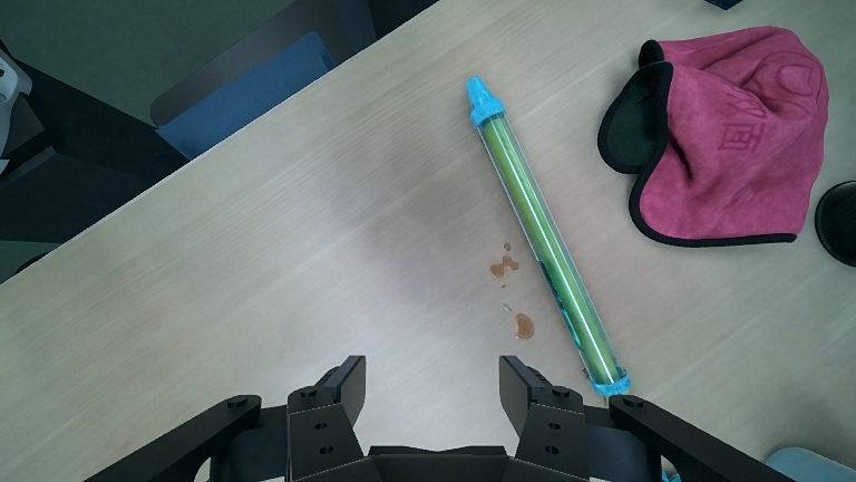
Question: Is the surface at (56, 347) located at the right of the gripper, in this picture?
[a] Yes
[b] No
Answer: b

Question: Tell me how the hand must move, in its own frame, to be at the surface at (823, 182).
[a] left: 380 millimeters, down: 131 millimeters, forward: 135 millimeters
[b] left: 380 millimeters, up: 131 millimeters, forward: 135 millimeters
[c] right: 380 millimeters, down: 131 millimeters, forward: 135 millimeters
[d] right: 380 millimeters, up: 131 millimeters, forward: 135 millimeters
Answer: d

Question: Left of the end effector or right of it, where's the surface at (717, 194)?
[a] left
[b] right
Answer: b

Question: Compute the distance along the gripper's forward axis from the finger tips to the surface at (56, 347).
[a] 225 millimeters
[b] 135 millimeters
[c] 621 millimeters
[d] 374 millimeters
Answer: b

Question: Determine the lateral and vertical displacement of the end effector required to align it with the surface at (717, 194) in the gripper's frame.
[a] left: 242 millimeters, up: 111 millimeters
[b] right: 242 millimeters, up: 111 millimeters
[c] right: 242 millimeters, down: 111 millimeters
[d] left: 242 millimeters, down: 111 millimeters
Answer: b

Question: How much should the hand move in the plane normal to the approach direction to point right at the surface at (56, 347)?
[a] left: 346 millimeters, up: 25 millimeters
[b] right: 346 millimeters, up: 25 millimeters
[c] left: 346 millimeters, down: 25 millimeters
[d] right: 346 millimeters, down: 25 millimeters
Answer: c

